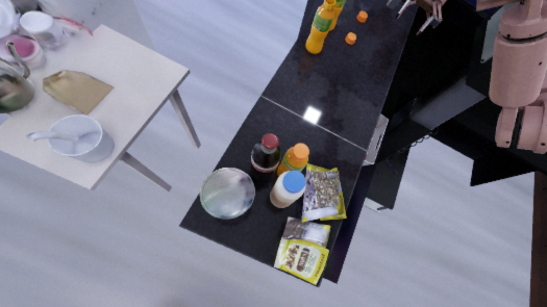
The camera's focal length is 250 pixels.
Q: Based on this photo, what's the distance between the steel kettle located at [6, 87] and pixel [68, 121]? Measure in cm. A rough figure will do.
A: 20
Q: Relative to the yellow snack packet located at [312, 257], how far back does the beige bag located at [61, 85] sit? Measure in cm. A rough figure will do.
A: 46
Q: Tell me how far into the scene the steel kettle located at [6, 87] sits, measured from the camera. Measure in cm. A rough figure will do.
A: 96
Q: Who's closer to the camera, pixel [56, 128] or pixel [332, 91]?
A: pixel [332, 91]
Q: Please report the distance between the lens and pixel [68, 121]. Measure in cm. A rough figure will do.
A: 95
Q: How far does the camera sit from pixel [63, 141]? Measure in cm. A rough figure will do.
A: 96
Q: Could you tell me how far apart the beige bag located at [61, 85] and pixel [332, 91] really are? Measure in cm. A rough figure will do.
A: 90
